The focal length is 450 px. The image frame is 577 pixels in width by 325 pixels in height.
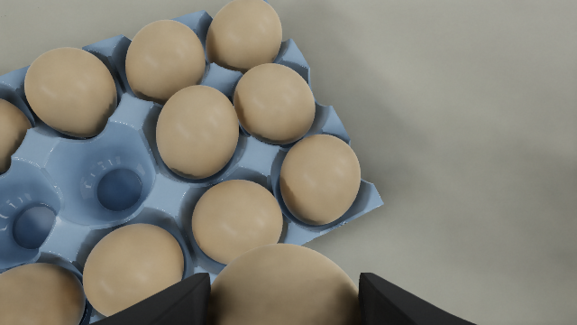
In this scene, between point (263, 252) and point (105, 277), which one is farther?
point (105, 277)

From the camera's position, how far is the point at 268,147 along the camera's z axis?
0.223m

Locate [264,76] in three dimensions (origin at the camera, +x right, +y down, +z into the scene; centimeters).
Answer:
(-1.2, -4.2, 21.9)

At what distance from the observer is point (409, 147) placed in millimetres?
270

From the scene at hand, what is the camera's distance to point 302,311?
8.4 centimetres

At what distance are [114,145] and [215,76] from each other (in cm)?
6.4

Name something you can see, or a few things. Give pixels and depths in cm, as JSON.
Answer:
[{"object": "brown egg", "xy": [81, 83], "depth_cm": 21.3}]

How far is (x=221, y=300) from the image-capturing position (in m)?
0.089

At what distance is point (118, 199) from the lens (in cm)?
24.1

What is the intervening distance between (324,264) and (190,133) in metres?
0.127

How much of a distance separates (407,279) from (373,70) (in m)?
0.130

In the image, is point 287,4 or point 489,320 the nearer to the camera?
point 489,320

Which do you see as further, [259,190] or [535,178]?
[535,178]

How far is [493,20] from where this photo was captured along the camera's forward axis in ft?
1.010

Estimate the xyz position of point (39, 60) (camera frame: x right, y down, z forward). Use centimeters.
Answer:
(-11.9, -4.8, 21.4)

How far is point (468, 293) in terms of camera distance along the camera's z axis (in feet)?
0.790

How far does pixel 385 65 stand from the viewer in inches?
11.42

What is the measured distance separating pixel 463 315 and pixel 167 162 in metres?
0.173
